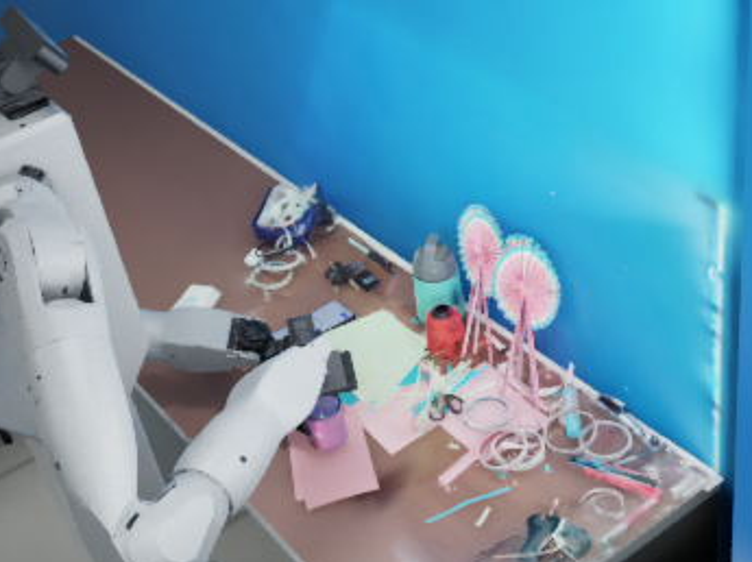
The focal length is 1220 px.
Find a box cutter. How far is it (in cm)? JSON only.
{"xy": [644, 482], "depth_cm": 197.6}
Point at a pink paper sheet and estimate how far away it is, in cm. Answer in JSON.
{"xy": [338, 471], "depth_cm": 211.1}
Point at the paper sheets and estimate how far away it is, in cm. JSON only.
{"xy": [380, 425], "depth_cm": 219.4}
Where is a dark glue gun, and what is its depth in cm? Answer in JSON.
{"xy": [576, 547], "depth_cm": 188.9}
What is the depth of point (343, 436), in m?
2.129
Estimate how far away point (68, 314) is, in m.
1.545
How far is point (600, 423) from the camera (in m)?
2.110
